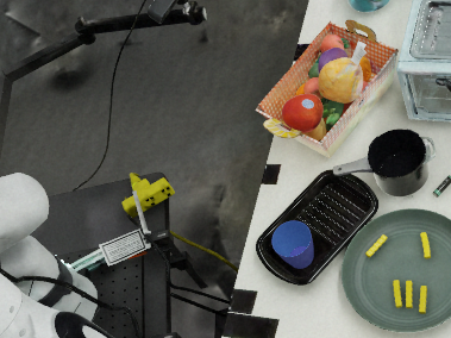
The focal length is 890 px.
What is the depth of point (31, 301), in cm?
118.9
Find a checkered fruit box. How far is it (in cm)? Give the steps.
Pixel: (382, 72)
Edges: (288, 138), (376, 33)
Apparent span = √((376 − 288)² + (138 − 33)²) = 137 px
Actual span ≈ 29.5 cm
Depth = focal length × actual span / apparent span = 890 × 29.5 / 137 = 191.6 cm
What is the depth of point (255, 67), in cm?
308.7
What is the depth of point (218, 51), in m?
3.17
